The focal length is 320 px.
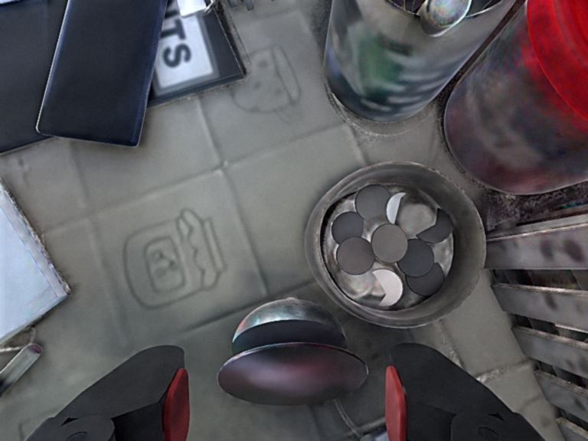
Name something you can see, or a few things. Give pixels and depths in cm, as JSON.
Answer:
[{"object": "coin", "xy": [355, 249], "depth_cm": 19.7}, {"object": "dark blue rectangular slab", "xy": [90, 39], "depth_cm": 22.6}, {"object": "silver call bell", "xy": [298, 344], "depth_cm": 14.7}]

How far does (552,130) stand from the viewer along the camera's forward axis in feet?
0.491

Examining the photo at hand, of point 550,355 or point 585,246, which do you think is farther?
point 550,355

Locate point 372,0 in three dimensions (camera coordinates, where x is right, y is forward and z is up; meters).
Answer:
(0.035, 0.142, 0.098)

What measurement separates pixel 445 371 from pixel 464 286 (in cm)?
5.2

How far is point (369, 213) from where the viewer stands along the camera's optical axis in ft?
0.658

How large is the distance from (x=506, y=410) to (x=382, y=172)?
0.124m

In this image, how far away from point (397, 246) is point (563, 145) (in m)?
0.093

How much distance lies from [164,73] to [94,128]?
0.205ft

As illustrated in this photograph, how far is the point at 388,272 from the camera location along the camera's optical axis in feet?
0.635

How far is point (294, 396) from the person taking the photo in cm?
19.0

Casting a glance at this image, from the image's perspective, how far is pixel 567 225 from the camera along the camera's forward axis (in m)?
0.144

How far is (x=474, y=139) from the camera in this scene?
195 mm

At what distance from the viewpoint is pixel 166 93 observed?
0.749 feet

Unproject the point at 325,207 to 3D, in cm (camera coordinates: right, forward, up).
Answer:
(1.7, 17.6, 0.7)

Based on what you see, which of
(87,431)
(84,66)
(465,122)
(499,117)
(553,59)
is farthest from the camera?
(84,66)

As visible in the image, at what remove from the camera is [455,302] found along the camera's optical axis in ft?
0.551

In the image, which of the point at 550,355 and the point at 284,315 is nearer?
the point at 284,315
